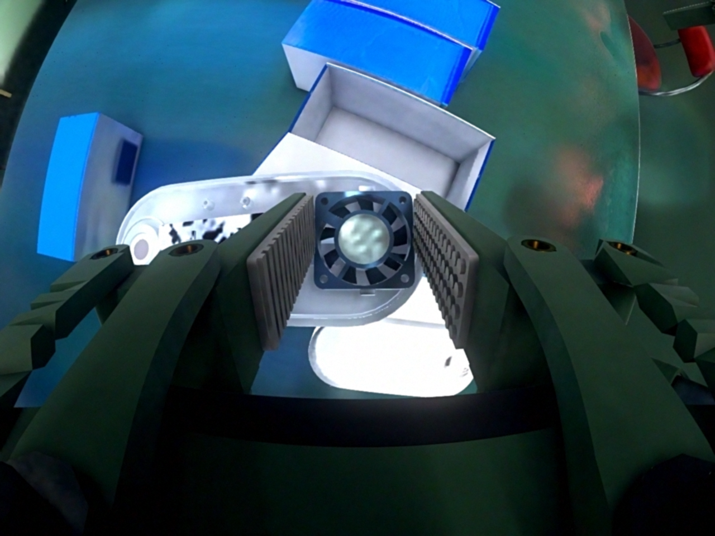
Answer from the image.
1. Estimate the camera's range to the point at (111, 48). Tell me briefly.
That's 350 millimetres.
2. Is the point at (495, 194) more in the foreground than the point at (477, 13)? Answer yes or no.
no
3. What distance is the folding carton at (93, 203) from the camera at? Tell me briefly.
About 291 millimetres.
4. Who's farther from the camera here, the point at (300, 360) or the point at (684, 406)? Tell me briefly.
The point at (300, 360) is farther.
5. Which is nearer to us in this shot, the point at (433, 99) or the point at (404, 152)? Tell me briefly.
It looks like the point at (433, 99) is nearer.
